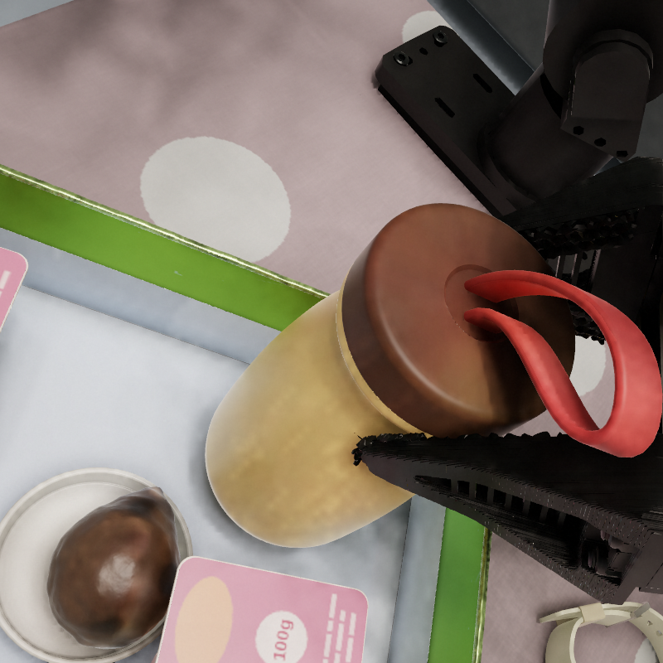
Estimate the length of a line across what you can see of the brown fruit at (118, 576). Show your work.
True size ≈ 4.3 cm
Edges: (88, 513), (146, 633)
Apparent size = sqrt((146 - 88)^2 + (633 - 513)^2) = 133 px
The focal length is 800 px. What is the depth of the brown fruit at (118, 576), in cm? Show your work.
Depth = focal length * true size / apparent size = 800 * 4.3 / 133 = 25.9 cm
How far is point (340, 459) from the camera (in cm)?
22.2
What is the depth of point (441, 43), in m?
0.476
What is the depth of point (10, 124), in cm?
35.2
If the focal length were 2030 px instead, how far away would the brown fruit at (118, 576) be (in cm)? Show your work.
Depth = focal length * true size / apparent size = 2030 * 4.3 / 133 = 65.6 cm
